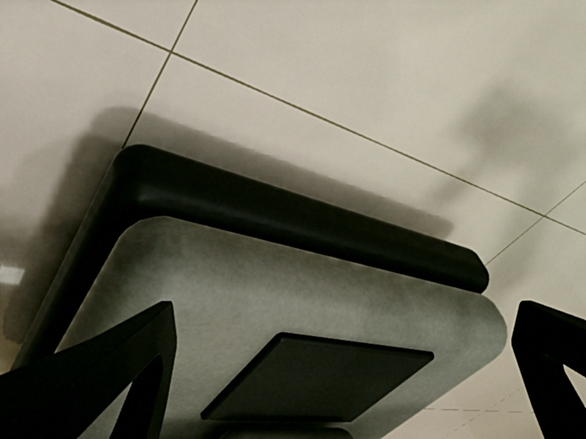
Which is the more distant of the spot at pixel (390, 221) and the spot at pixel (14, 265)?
the spot at pixel (390, 221)
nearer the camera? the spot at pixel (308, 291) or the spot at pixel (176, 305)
the spot at pixel (176, 305)
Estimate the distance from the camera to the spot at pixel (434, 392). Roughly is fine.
approximately 61 centimeters
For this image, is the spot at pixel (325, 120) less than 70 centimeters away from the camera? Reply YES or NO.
YES
